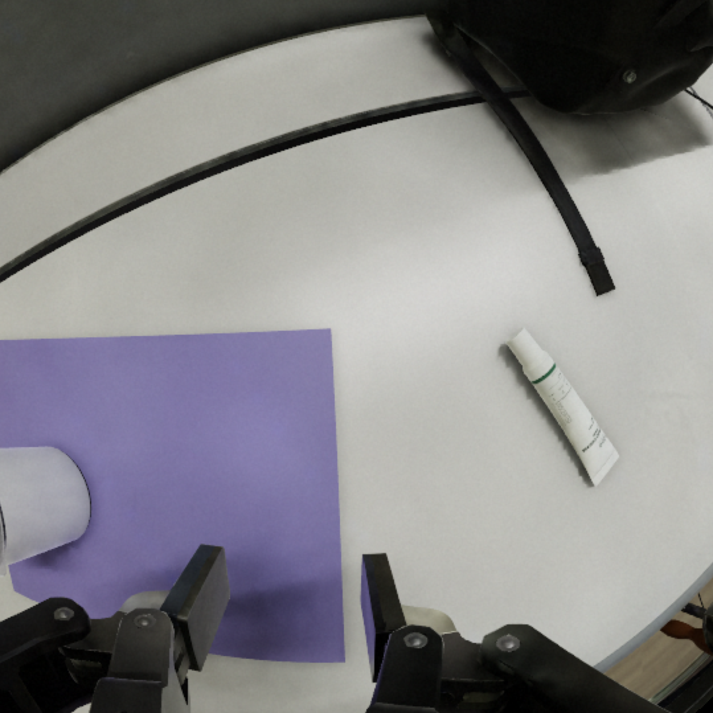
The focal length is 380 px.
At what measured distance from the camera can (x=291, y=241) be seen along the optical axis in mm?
273

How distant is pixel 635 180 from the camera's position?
0.979 ft

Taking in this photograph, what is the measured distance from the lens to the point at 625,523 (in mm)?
249

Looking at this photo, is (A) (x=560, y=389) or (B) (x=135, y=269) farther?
(B) (x=135, y=269)

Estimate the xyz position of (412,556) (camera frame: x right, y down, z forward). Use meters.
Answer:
(0.041, 0.144, 0.244)

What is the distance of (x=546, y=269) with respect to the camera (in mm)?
278

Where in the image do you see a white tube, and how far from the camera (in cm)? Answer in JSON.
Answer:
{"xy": [566, 406], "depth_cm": 24.1}

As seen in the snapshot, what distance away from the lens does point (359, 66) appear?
30.3 cm

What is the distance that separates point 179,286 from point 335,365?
13.6 centimetres

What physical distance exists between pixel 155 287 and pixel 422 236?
0.22 meters

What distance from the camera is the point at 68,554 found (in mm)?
225

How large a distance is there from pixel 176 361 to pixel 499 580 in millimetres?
295

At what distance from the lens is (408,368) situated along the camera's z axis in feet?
0.86

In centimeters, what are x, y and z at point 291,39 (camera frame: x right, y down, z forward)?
(-6.7, -35.5, 31.0)

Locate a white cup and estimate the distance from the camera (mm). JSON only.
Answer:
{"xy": [31, 520], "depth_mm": 162}

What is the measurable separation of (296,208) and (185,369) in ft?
0.50

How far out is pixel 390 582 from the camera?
0.09 metres

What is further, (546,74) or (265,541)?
(546,74)

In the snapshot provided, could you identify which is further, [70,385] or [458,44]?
[458,44]
